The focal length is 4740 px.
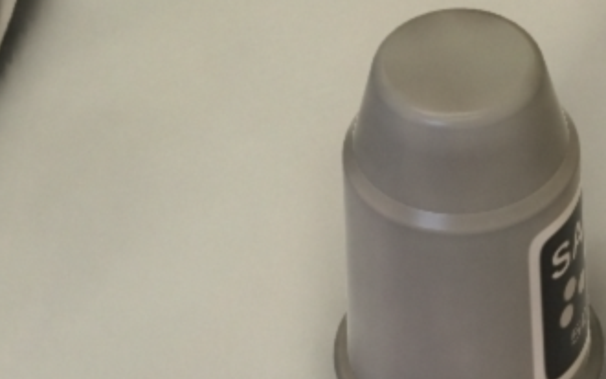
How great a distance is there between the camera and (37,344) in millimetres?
827

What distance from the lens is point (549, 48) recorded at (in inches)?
34.40

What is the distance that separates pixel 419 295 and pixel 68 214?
9.3cm

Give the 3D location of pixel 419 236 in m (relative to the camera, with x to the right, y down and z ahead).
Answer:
(0.019, 0.008, 0.771)

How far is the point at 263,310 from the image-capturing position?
2.723 ft

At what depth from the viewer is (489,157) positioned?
763 mm

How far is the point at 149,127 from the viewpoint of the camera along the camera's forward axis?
34.03 inches

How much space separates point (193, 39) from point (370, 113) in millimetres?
116

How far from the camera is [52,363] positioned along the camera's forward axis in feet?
2.701

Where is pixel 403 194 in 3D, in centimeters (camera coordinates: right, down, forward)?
(1.6, 0.1, 76.9)

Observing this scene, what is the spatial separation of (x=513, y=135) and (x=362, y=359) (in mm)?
60

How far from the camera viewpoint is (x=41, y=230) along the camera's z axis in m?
0.847

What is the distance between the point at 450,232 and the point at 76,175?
0.110 meters

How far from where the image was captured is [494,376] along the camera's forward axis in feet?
2.596
